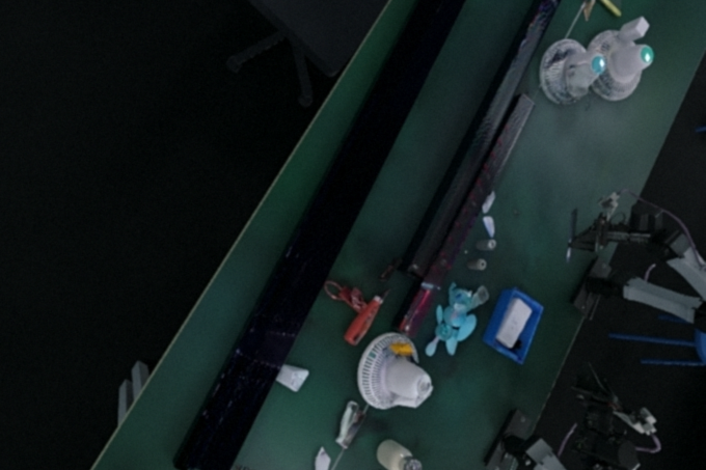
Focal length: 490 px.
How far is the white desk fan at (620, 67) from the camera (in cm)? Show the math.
True size ≈ 24.0 cm
Opposite edges: (615, 31), (625, 97)
Apparent size = √((625 - 615)² + (97 - 31)²) = 67 px
Distance = focal length · true size / apparent size = 490 · 24.0 / 67 = 175.5 cm
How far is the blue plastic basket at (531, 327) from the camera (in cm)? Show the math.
True size ≈ 20.2 cm
Opposite edges: (501, 352), (525, 294)
Apparent size = √((525 - 501)² + (352 - 294)²) = 63 px
Distance = focal length · true size / apparent size = 490 · 20.2 / 63 = 157.1 cm
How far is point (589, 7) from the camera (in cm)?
179.2
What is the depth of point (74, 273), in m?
1.84
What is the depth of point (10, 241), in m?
1.77
